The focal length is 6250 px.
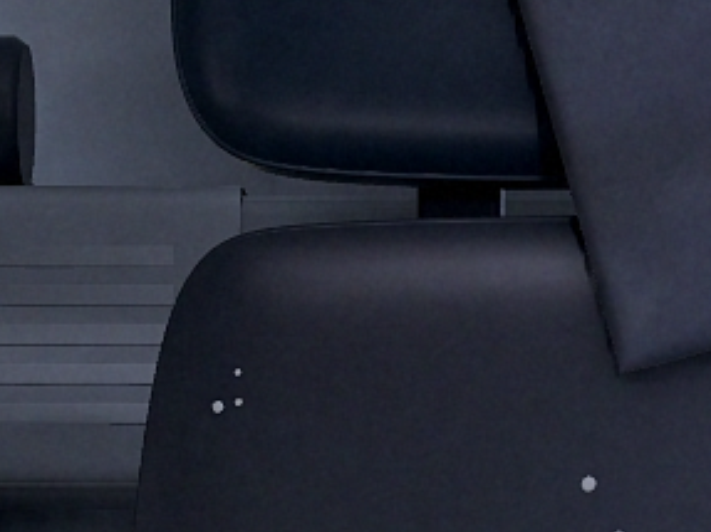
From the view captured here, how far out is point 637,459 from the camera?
1684 millimetres

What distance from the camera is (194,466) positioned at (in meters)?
1.694

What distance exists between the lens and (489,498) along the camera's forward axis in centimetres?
168.5

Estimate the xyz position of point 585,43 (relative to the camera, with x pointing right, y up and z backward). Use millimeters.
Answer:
(62, 60, -1692)

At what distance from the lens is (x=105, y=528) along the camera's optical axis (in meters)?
2.145

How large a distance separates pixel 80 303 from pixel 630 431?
1.452 ft

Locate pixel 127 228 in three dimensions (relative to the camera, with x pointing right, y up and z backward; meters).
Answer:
(-0.077, 0.012, -2.099)

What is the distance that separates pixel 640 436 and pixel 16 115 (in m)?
0.471

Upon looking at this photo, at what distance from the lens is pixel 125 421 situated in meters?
2.087

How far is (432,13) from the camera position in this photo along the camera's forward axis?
1711 mm

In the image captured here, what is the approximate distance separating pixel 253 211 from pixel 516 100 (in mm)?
398

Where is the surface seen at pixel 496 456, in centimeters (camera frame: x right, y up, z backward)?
(3.8, -5.1, -168.7)

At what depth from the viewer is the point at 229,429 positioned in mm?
1694

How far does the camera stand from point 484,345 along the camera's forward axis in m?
1.693

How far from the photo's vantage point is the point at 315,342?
1697mm
